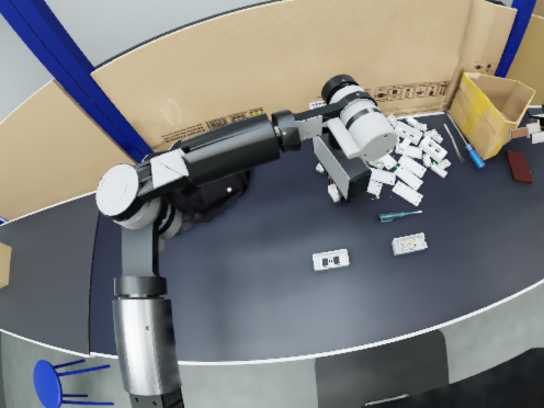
From the camera's viewpoint, the farther of the spot at pixel 332,341 and the brown taped carton seen at 503,111 is the brown taped carton seen at 503,111.
From the camera's viewpoint, the farther of the spot at pixel 371,350 and the white housing seen at 342,258 is the spot at pixel 371,350.
From the camera's viewpoint, the farther of the spot at pixel 478,9 and the dark red rectangular slab seen at 517,173 is the dark red rectangular slab seen at 517,173.
From the camera's viewpoint, the farther of the spot at pixel 80,225 and the spot at pixel 400,46 is the spot at pixel 80,225.
From the camera's viewpoint, the farther of the spot at pixel 351,325 and the spot at pixel 212,305 is the spot at pixel 212,305.
The distance from the brown taped carton seen at 503,111 to the spot at pixel 371,350 is 98.6 cm.
The distance separating the spot at pixel 80,225 and the dark red rectangular slab seen at 517,173 is roughly 147.1 cm.
The straight-line distance between the spot at pixel 351,325 and the white housing seen at 342,258 is 15.5 cm.
